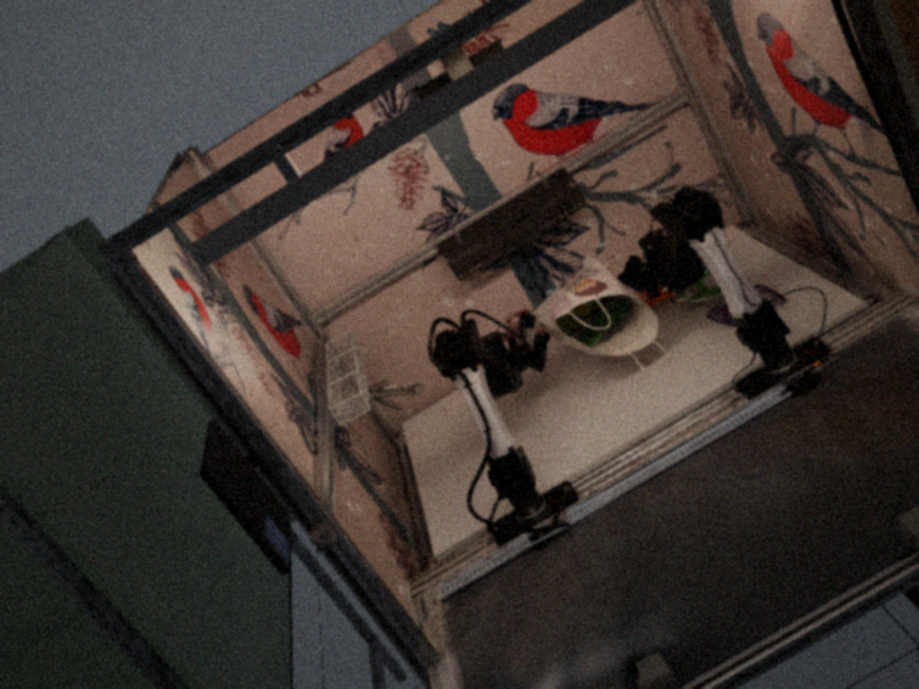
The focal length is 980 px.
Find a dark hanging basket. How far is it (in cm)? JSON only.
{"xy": [563, 181], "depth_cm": 263.4}
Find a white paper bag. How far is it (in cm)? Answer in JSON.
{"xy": [625, 338], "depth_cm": 240.9}
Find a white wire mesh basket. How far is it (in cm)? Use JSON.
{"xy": [335, 401], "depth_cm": 231.6}
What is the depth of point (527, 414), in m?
2.505
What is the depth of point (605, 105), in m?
2.640
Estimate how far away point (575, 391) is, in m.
2.476
